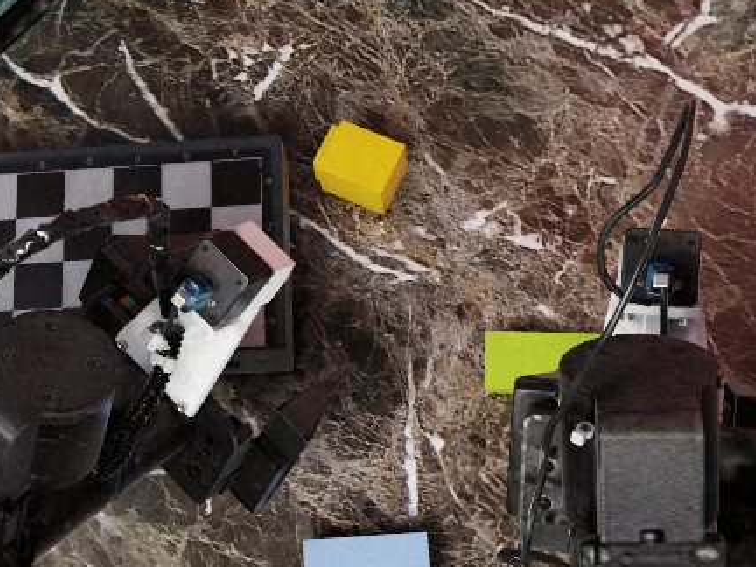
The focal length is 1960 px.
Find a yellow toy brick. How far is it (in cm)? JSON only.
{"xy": [378, 165], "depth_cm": 106.9}
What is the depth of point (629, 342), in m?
0.734
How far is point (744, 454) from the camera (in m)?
0.804
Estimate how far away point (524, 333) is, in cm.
103.6
